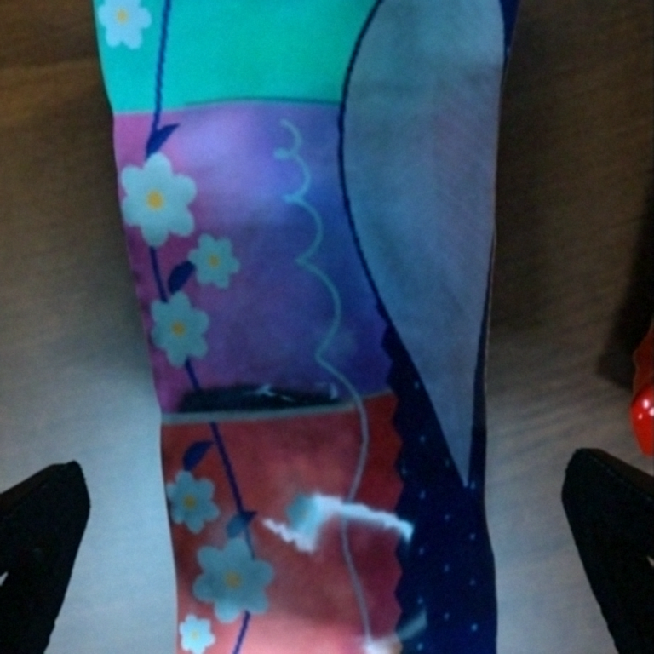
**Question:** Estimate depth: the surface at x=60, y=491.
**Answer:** approx. 81 mm

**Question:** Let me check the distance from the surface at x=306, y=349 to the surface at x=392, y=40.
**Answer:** approx. 52 mm

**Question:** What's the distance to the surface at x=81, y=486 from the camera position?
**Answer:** approx. 88 mm

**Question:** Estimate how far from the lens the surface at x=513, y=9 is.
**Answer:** approx. 69 mm

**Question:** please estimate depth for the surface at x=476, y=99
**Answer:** approx. 71 mm

